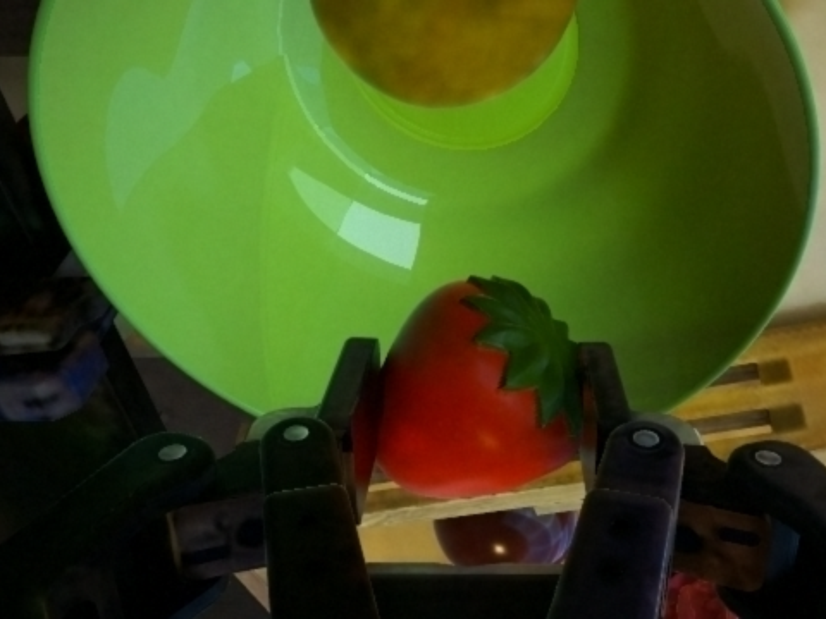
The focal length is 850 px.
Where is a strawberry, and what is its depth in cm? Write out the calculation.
Pixel: (474, 379)
Edges: (479, 277), (479, 496)
Size in pixels = 496 − 277 = 219 px
True size ≈ 4.4 cm
Depth = focal length × true size ÷ size in pixels = 850 × 4.4 ÷ 219 = 17.1 cm
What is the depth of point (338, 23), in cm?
18.0
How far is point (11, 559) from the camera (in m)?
0.107
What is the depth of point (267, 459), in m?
0.130
